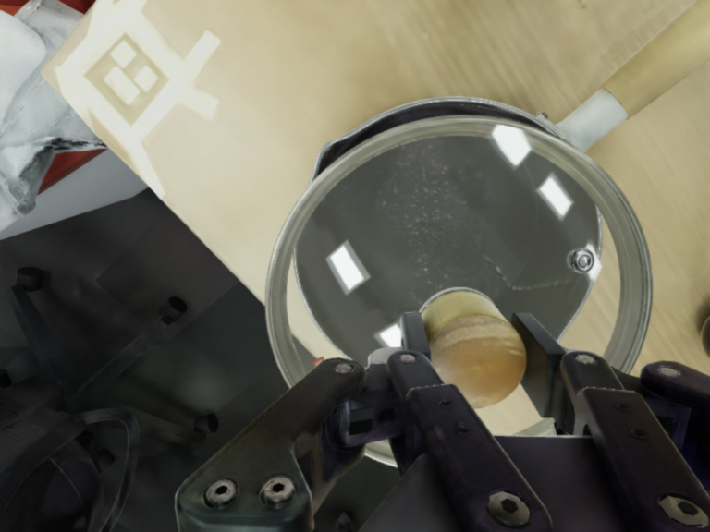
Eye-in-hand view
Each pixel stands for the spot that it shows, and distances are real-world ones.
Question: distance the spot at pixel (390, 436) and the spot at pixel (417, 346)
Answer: 2.8cm

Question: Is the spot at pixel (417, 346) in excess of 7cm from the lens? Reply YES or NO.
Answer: YES

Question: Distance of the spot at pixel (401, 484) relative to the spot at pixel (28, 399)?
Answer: 91.6cm

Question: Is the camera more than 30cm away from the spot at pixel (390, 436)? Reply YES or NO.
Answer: NO

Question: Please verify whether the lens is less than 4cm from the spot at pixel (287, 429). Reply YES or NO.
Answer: NO

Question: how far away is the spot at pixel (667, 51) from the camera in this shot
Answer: 18.6cm

